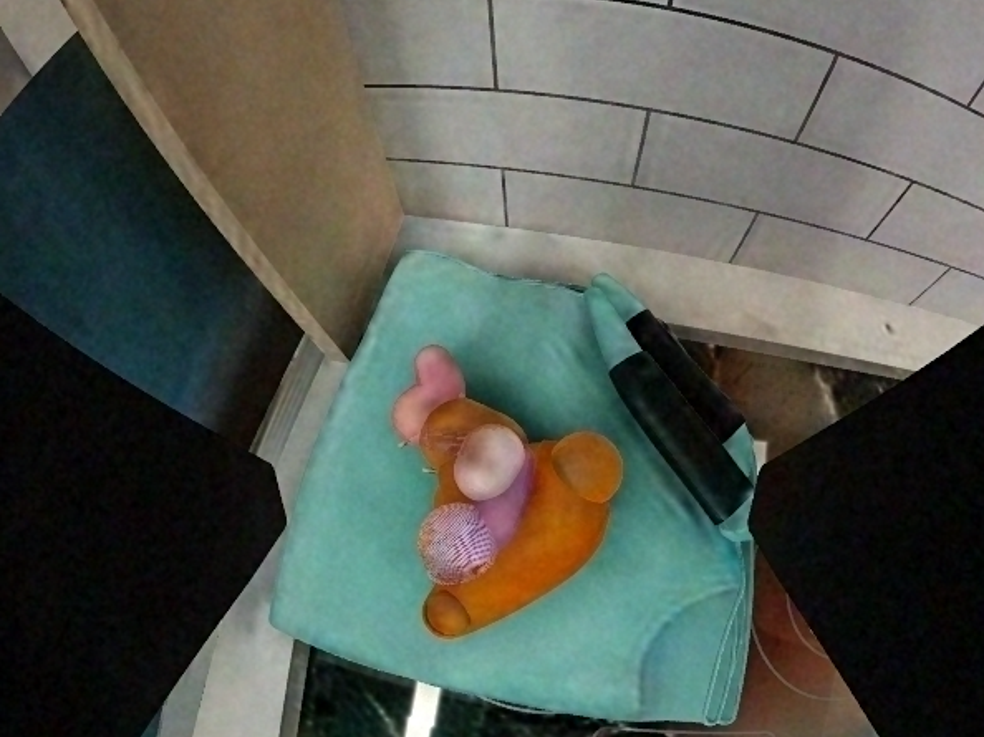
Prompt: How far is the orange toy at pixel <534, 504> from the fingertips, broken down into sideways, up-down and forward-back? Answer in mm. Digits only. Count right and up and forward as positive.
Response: (3, -27, 40)

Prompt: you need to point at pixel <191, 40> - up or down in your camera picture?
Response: up

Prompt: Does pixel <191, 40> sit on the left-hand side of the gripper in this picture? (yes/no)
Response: yes

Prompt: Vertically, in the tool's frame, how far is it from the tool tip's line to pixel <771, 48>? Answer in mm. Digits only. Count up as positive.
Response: 90

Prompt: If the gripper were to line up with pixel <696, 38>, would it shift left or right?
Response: right

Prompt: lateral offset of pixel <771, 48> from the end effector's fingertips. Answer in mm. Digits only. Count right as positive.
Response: 69

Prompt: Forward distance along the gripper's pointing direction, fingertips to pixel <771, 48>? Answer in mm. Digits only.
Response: 69

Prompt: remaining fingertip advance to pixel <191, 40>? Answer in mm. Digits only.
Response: 26

